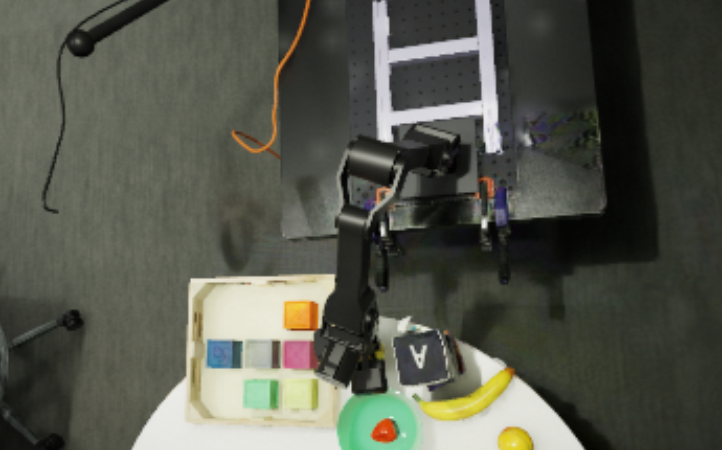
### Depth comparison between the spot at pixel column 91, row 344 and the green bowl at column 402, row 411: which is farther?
the spot at pixel column 91, row 344

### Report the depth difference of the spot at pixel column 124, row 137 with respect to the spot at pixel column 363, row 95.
~1.04 metres

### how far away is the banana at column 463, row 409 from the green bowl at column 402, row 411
~0.12 metres

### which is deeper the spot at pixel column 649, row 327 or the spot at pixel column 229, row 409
the spot at pixel column 649, row 327

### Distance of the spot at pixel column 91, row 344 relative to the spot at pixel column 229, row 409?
~1.15 metres

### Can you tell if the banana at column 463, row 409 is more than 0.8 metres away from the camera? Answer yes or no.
yes

